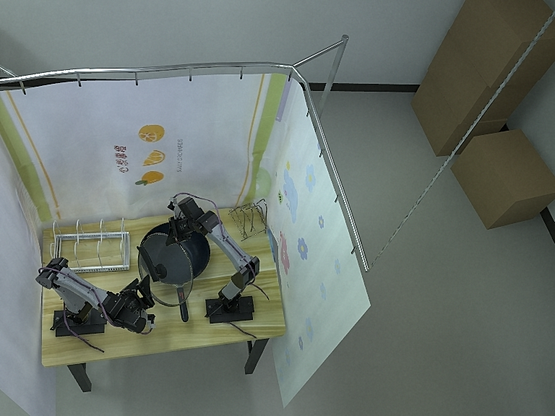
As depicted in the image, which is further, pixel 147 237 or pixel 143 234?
pixel 143 234

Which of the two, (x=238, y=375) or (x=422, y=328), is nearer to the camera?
(x=238, y=375)

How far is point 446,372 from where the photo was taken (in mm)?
3067

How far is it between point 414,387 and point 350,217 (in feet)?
6.257

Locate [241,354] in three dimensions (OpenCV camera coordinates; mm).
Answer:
(-206, 832, 2915)

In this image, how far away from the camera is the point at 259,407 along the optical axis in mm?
2779

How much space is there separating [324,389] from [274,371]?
0.297m

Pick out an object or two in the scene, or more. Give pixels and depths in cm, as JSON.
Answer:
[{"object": "clear glass lid", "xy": [169, 282], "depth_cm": 206.2}, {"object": "white wire dish rack", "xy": [108, 235], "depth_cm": 234.9}]

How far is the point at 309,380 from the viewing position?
9.520 feet

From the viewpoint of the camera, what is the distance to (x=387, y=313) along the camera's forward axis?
321.0cm

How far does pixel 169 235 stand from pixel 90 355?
585 mm

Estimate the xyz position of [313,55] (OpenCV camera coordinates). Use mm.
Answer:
(126, -538, 1822)

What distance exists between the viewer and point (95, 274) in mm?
2252

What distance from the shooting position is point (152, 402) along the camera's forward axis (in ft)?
8.865

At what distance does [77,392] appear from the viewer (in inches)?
105.00

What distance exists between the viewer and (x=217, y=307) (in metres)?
2.247

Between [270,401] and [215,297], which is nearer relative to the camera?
[215,297]

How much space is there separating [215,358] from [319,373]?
597mm
